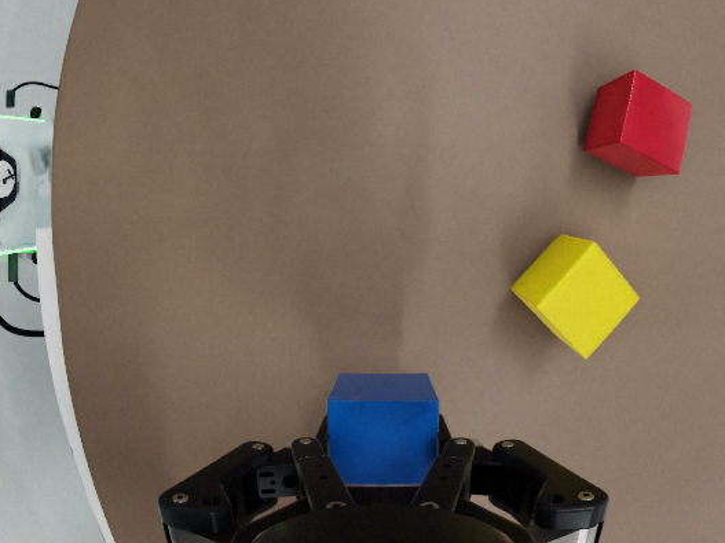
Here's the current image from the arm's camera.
> Please report the distance between the lens and the red block near (654, 132).
18.1 cm
> From where this photo was taken, how far away is the yellow block near (585, 293)?
19.8 cm
> The spot at (355, 70) is how far from the camera?
22.8 cm
> How far into the scene is the spot at (19, 198), counting from the camera?
30.1 cm
